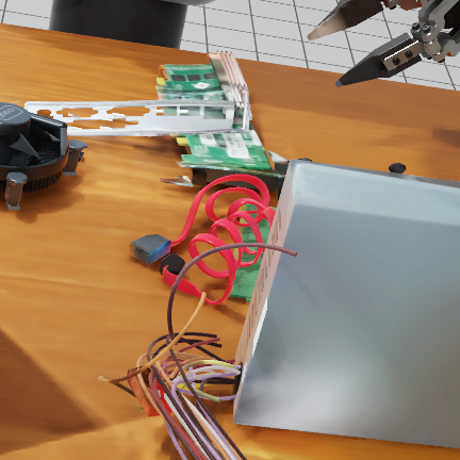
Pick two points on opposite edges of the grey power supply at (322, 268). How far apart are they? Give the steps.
Physical size ≈ 16.2 cm
Edge pixels: (322, 163), (322, 433)
Apparent size = 433 − 163 = 270 px
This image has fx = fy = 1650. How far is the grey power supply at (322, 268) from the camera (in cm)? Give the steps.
Distance from the camera = focal length × physical size ÷ apparent size = 1650 × 16.2 ÷ 270 = 99.0 cm
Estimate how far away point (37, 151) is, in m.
1.199
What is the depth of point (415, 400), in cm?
97.6
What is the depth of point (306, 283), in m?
0.926
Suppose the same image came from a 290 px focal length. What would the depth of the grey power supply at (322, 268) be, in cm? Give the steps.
Distance from the camera = focal length × physical size ÷ apparent size = 290 × 16.2 ÷ 270 = 17.4 cm
